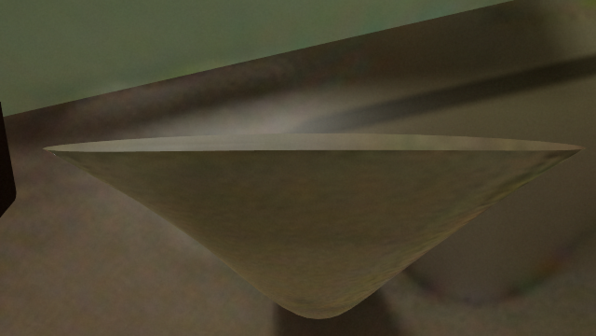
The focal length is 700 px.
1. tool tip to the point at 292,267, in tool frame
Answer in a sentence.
Measured from the fingertips in the gripper frame, the point at 292,267 lies 0cm to the left, 4cm down and 3cm forward.
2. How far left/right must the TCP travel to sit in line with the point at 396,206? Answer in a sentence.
Taken left-right from the claw, the point at 396,206 is located 1cm to the right.
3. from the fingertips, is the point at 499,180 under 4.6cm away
yep
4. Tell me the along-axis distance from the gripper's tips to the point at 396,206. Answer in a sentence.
Moving straight along its axis, the tool tip reaches the level of the point at 396,206 after 1cm.
